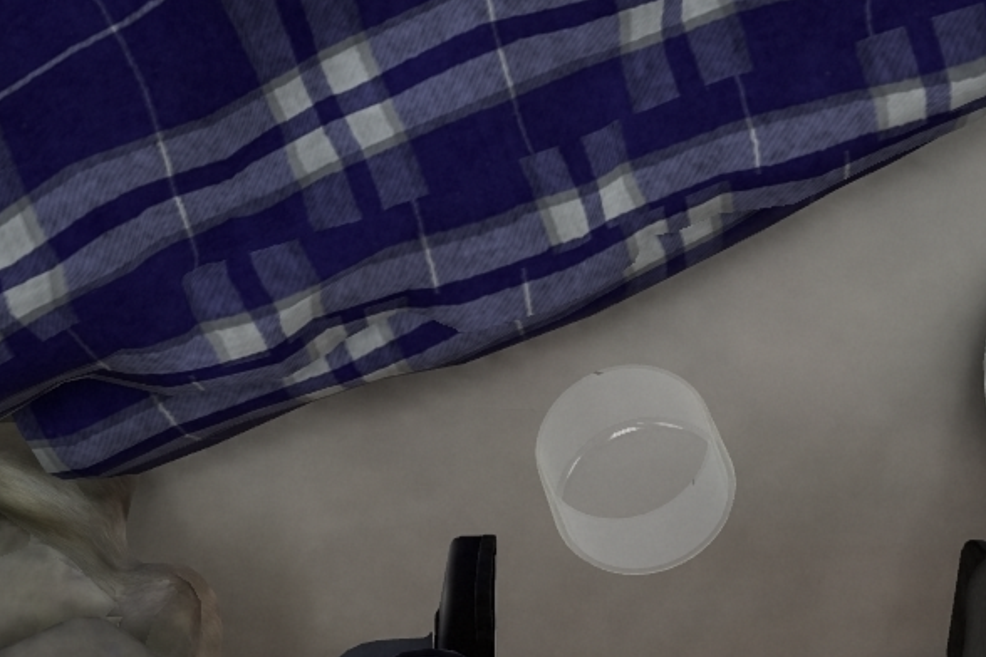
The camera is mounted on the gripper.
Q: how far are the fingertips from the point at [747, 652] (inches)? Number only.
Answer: 6.5
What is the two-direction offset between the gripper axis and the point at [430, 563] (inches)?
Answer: left by 2.1; down by 2.1
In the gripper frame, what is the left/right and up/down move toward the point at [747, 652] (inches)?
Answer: right by 1.4; down by 3.5
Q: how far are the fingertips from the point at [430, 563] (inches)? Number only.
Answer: 5.4
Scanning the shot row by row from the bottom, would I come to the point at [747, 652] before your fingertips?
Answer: yes
